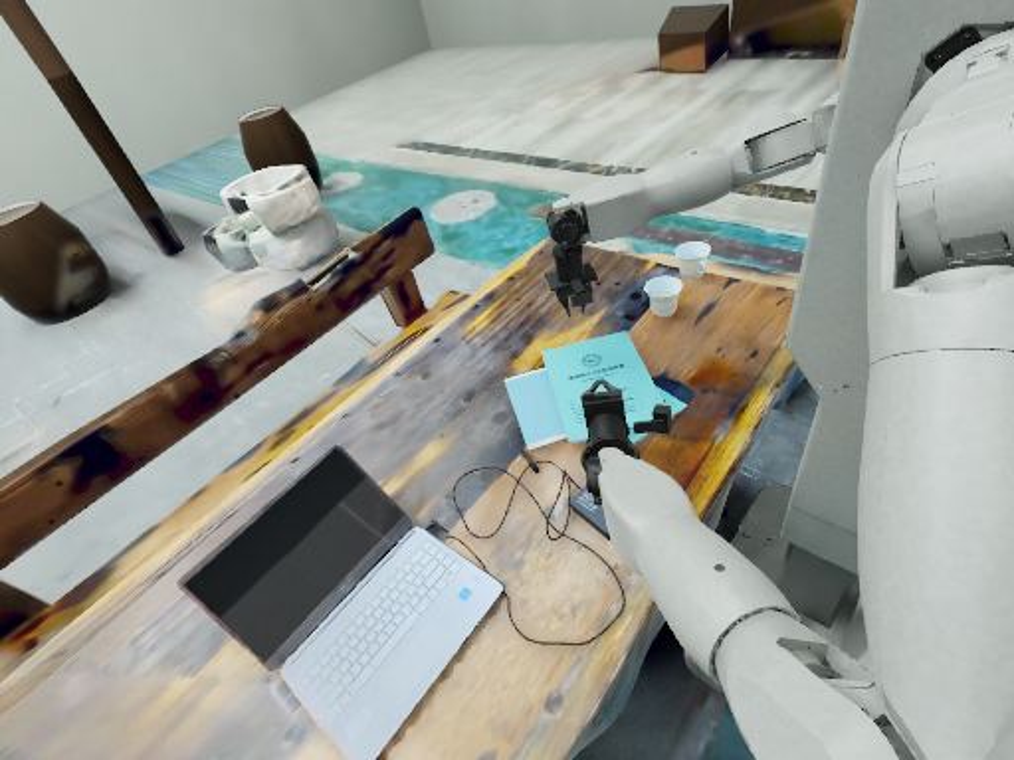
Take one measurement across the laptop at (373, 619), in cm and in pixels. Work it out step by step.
True size ≈ 40.2 cm
Endpoints: (264, 505), (433, 682)
Size in pixels = √((433 − 264)² + (682 − 505)²) = 245 px
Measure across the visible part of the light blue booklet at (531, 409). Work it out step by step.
True size ≈ 9.1 cm
Endpoints: (517, 414), (556, 401)
Size in pixels = √((556 − 517)² + (414 − 401)²) = 41 px
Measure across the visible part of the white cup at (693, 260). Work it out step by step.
True size ≈ 10.5 cm
Endpoints: (693, 241), (693, 279)
Size in pixels = 279 − 241 = 38 px
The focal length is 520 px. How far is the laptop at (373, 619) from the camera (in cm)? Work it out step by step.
Distance = focal length × true size / size in pixels = 520 × 40.2 / 245 = 85.3 cm
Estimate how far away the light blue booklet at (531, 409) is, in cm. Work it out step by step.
Distance = focal length × true size / size in pixels = 520 × 9.1 / 41 = 115.4 cm
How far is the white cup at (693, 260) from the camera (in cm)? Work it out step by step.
Distance = focal length × true size / size in pixels = 520 × 10.5 / 38 = 143.7 cm
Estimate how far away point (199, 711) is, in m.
0.824
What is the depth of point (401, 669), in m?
0.792
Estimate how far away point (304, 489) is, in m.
0.921
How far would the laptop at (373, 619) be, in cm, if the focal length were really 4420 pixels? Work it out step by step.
Distance = focal length × true size / size in pixels = 4420 × 40.2 / 245 = 725.2 cm
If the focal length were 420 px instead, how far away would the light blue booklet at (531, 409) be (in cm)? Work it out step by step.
Distance = focal length × true size / size in pixels = 420 × 9.1 / 41 = 93.2 cm
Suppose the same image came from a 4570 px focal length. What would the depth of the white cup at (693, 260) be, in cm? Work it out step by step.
Distance = focal length × true size / size in pixels = 4570 × 10.5 / 38 = 1262.8 cm
